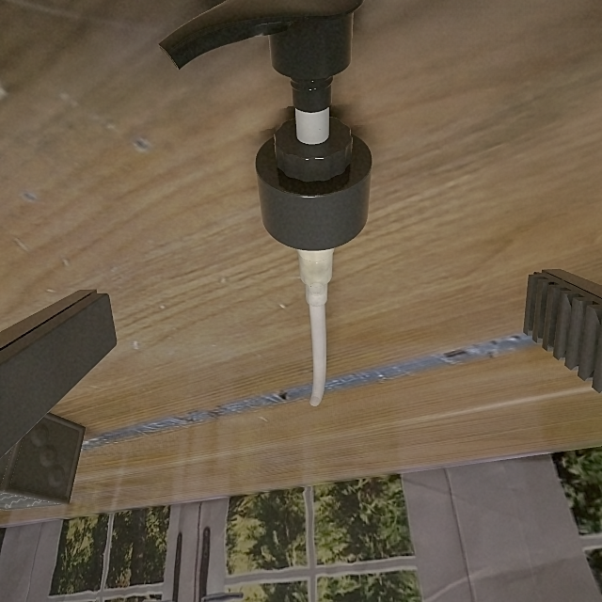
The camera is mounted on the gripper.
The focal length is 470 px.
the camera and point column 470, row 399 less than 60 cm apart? Yes.
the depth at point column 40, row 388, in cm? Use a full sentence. Measured from the camera, point column 40, row 388 is 7.0 cm away.
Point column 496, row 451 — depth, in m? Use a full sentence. From the lens, point column 496, row 451 is about 0.443 m away.
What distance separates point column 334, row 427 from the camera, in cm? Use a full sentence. The distance from the camera to point column 334, row 427 is 36.8 cm.
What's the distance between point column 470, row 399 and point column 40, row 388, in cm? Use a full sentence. The distance from point column 470, row 399 to point column 40, row 388 is 29.9 cm.
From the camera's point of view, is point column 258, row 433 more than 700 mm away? No.
